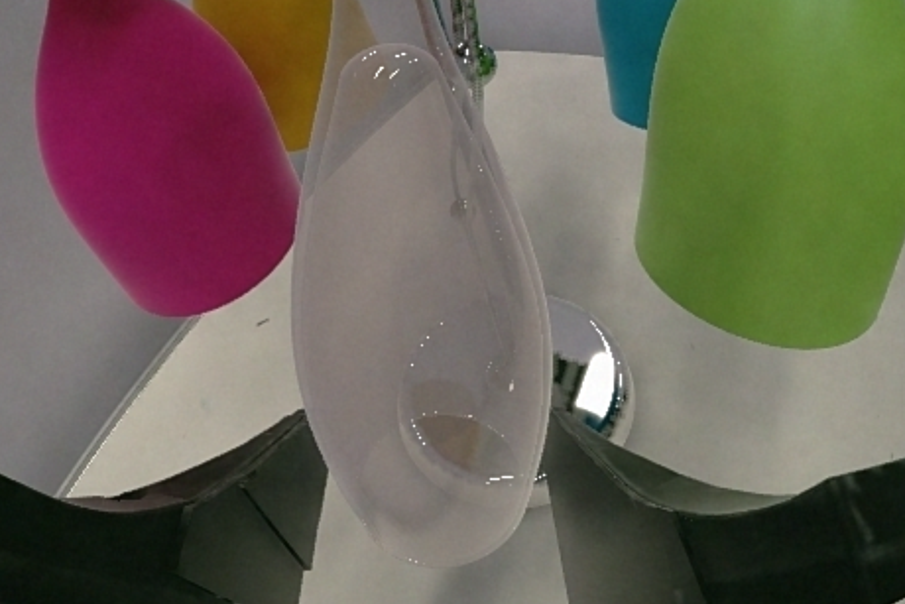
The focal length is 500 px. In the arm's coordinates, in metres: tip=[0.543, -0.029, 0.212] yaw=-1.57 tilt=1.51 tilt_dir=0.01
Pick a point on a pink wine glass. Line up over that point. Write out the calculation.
Pink wine glass: at (126, 87)
Spot straight below the gripper: (490, 541)
Gap right in the picture ≈ -0.059 m
Gap up in the picture ≈ 0.036 m
Picture right, in the arm's axes = (cos(yaw), sin(yaw)) = (cos(-1.57), sin(-1.57)) = (0.001, -1.000)
Picture up, in the arm's axes = (-sin(yaw), cos(yaw)) = (1.000, 0.001)
Move = gap right * picture right + gap up * picture up = -0.059 * (0.001, -1.000) + 0.036 * (1.000, 0.001) = (0.036, 0.059) m
Goal = tip + move = (0.543, -0.029) + (0.036, 0.059) = (0.579, 0.030) m
Length of the move = sqrt(0.036^2 + 0.059^2) = 0.069 m
Lined up to begin with (within 0.02 m)? 0.069 >= 0.02, so no
